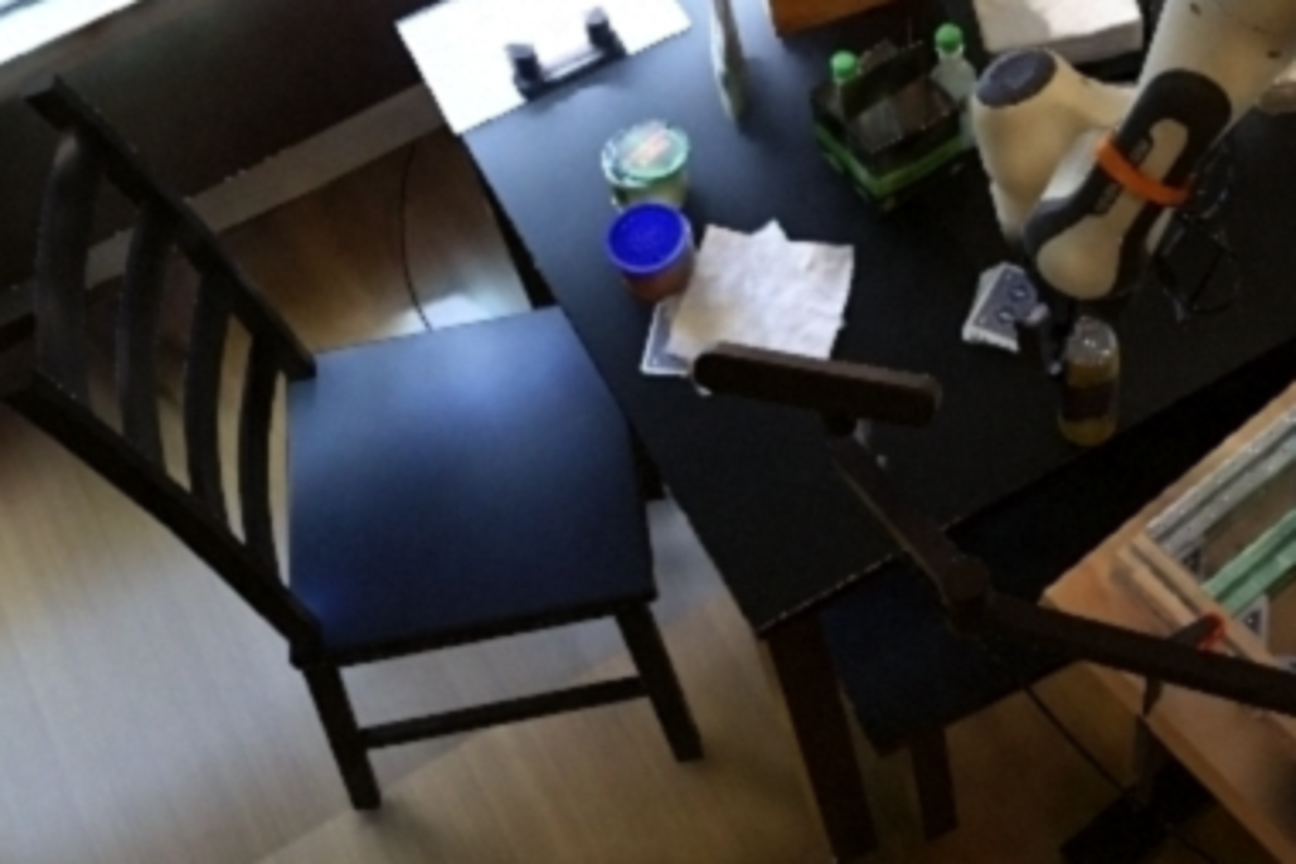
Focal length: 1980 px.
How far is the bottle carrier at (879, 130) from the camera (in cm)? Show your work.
Actual size ≈ 15.5 cm
Opposite edges: (826, 162), (946, 91)
Apparent size = √((946 - 826)² + (162 - 91)²) = 139 px
Depth = focal length · actual size / apparent size = 1980 · 15.5 / 139 = 220.8 cm
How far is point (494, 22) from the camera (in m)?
2.352
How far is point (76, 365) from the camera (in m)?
1.888
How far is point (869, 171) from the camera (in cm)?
205.8
